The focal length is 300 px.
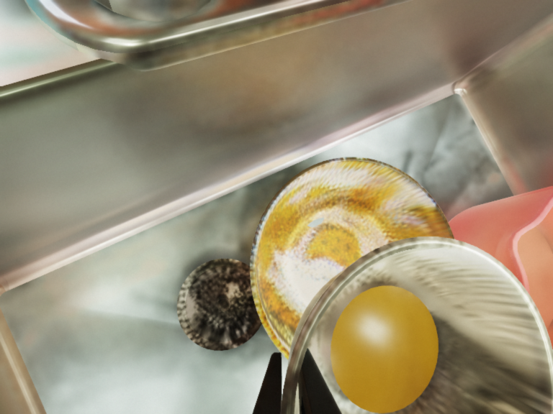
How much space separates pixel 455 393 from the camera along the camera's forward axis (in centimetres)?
14.5

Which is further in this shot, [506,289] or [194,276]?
[194,276]

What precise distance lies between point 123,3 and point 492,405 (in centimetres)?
20.1

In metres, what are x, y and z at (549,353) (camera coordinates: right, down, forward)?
(0.109, 0.058, 0.118)

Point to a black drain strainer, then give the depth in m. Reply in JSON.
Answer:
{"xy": [225, 282], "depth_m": 0.252}

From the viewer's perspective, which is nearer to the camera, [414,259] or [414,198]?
[414,259]

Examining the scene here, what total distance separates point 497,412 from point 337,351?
0.073 metres

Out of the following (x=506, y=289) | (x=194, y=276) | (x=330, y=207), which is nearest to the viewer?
(x=506, y=289)

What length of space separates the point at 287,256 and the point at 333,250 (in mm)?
45

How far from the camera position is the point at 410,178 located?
9.66 inches

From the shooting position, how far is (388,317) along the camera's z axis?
0.147m

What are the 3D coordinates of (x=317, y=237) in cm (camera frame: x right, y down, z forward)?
(3.9, 2.9, 27.7)

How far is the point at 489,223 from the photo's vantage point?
0.241m

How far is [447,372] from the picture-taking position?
0.150 meters

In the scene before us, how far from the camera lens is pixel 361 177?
0.262 meters

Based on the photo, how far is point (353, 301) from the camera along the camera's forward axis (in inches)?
5.64

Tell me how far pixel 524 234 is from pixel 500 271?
261 mm

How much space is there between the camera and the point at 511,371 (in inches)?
5.12
